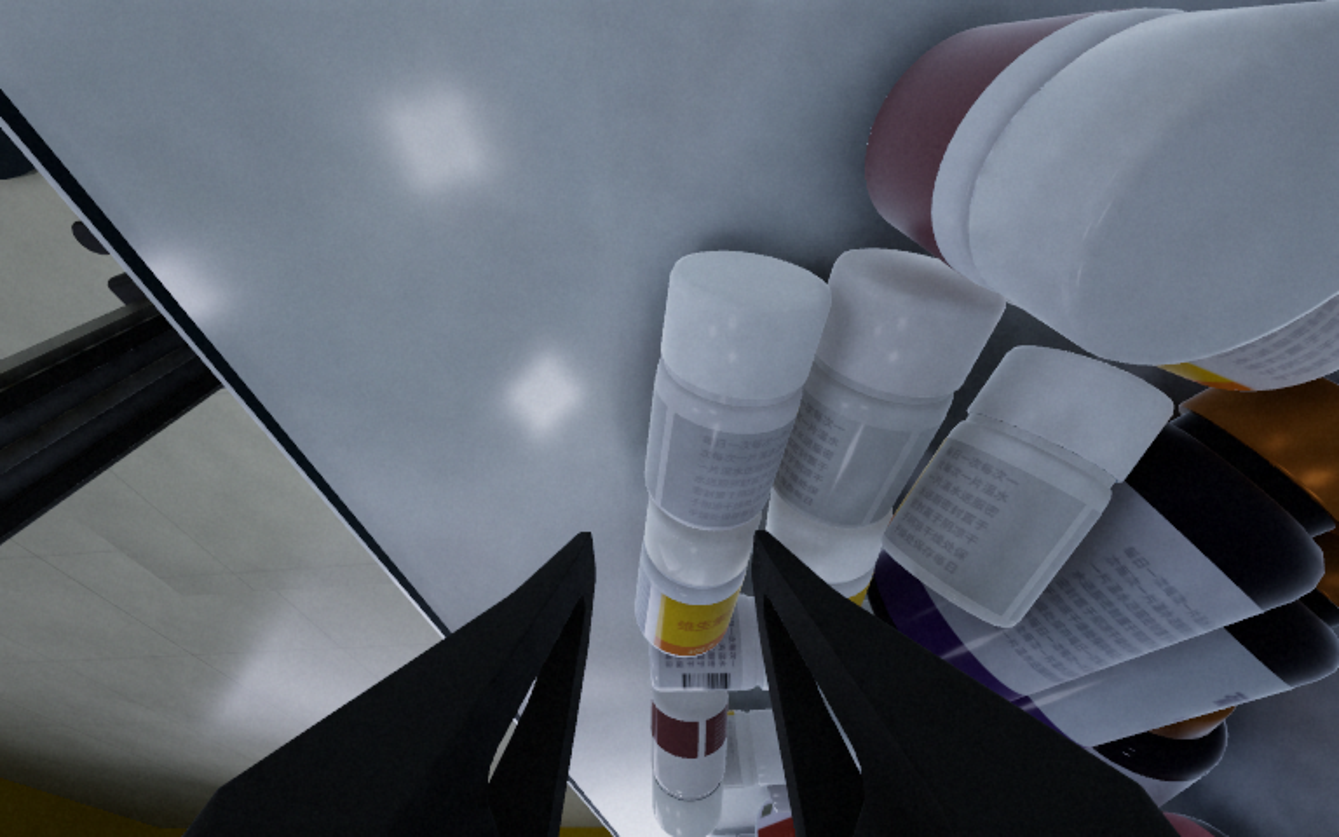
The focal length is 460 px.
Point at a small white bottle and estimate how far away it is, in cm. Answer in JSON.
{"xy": [994, 532], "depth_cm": 8.9}
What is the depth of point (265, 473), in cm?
111.7
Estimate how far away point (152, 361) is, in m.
0.476
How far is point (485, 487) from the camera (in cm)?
13.7
